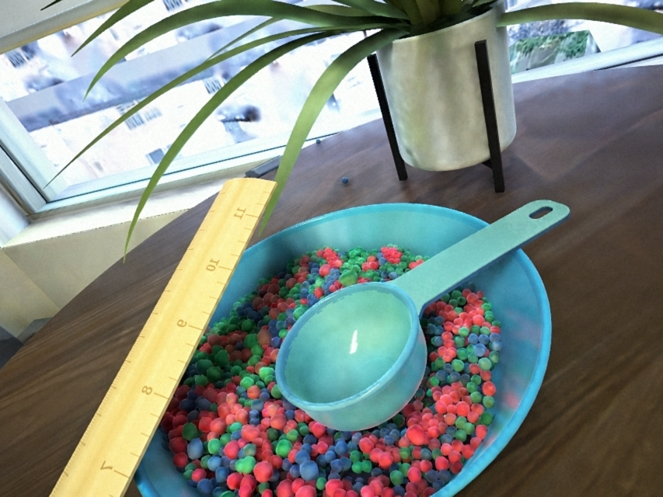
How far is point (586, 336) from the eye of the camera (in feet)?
0.686

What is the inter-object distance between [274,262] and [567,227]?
7.49 inches

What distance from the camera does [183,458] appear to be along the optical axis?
167mm

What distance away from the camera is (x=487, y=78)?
0.287 meters

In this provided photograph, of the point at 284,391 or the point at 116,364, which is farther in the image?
the point at 116,364

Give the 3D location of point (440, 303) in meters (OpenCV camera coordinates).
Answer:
(0.051, 0.026, 0.202)

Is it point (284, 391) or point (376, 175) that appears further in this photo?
point (376, 175)

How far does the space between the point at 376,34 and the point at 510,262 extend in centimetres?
20.3

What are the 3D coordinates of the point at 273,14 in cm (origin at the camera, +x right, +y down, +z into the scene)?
(-3.9, -16.0, 29.8)

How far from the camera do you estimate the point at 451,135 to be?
1.038 feet

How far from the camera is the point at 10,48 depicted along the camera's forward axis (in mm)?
951

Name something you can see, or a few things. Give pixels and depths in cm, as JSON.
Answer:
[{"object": "potted green plant", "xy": [448, 103], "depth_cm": 30.3}, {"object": "teal measuring scoop", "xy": [355, 345], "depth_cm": 20.0}, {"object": "yellow wooden ruler", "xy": [178, 338], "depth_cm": 16.3}]

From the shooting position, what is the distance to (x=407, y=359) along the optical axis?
5.87 inches

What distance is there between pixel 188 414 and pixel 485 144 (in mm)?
267

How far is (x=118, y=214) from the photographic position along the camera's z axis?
3.822 feet

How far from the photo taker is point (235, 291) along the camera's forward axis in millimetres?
245

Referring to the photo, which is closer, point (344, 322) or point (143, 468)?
point (143, 468)

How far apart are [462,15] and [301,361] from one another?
25.5 centimetres
